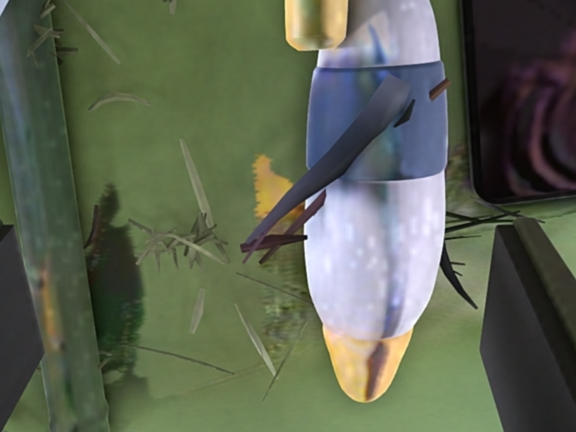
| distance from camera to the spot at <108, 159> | 26.8 cm |
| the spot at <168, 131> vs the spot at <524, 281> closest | The spot at <524, 281> |
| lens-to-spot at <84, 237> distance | 27.6 cm |
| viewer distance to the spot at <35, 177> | 25.2 cm |
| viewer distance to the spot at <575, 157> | 25.5 cm |
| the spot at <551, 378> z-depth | 9.1 cm |
